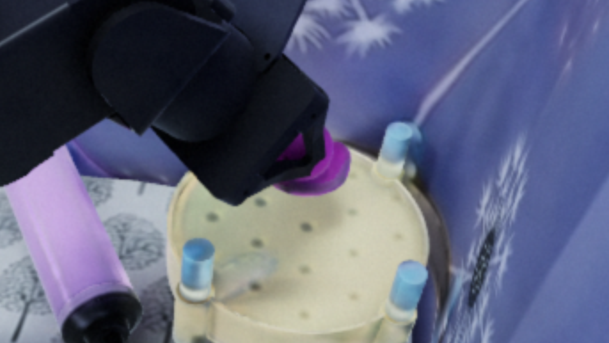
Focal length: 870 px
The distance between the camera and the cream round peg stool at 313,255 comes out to 514 mm.
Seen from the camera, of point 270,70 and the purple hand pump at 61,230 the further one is the purple hand pump at 61,230.
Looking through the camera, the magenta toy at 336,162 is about 495 mm away.
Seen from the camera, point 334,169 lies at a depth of 494 mm.
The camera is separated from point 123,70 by 314 mm.
